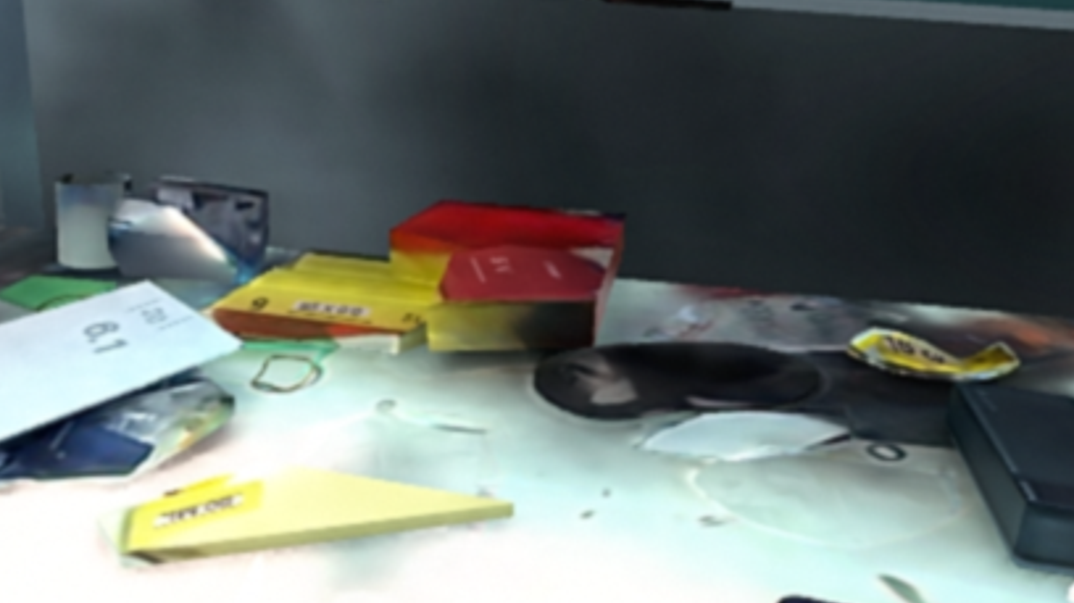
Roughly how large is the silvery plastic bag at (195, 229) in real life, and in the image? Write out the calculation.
True span ≈ 11.3 cm
Edges: (108, 223), (268, 235)
Apparent span = √((268 - 108)² + (235 - 223)²) = 160 px
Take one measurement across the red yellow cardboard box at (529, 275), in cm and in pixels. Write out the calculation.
True span ≈ 15.0 cm
Edges: (400, 275), (615, 275)
Apparent span = 615 - 400 = 215 px
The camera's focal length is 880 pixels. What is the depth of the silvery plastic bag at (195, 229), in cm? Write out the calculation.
Distance = focal length · true span / apparent span = 880 · 11.3 / 160 = 62.1 cm
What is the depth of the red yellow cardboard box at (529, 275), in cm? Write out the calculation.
Distance = focal length · true span / apparent span = 880 · 15.0 / 215 = 61.4 cm
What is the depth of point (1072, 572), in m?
0.366
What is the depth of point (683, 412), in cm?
49.3
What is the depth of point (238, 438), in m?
0.431
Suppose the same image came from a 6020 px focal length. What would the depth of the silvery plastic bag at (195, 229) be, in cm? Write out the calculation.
Distance = focal length · true span / apparent span = 6020 · 11.3 / 160 = 425.2 cm
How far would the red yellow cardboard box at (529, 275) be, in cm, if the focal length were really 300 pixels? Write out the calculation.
Distance = focal length · true span / apparent span = 300 · 15.0 / 215 = 20.9 cm
